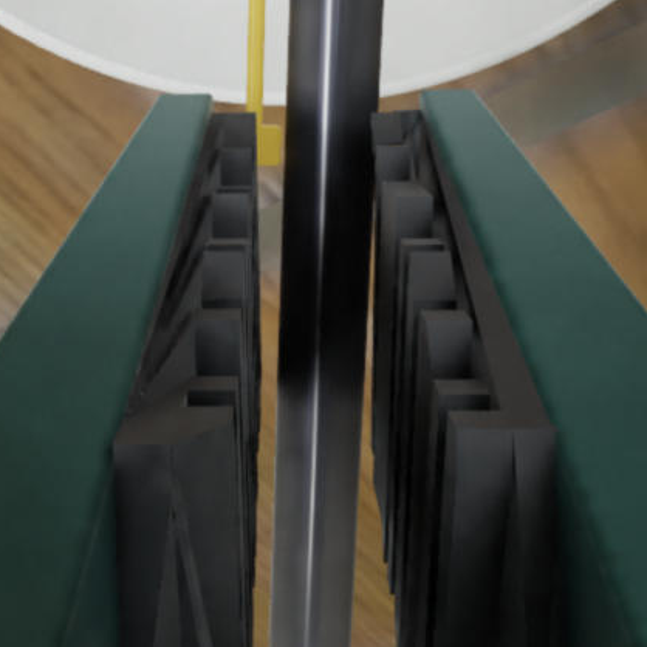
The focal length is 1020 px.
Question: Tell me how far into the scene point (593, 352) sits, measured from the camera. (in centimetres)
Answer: Around 4 centimeters.

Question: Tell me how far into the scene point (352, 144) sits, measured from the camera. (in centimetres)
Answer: Around 7 centimeters.

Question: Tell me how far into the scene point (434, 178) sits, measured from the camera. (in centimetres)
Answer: Around 6 centimeters.

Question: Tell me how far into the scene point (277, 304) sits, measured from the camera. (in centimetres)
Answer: Around 28 centimeters.

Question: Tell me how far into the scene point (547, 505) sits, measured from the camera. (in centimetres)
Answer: Around 4 centimeters.

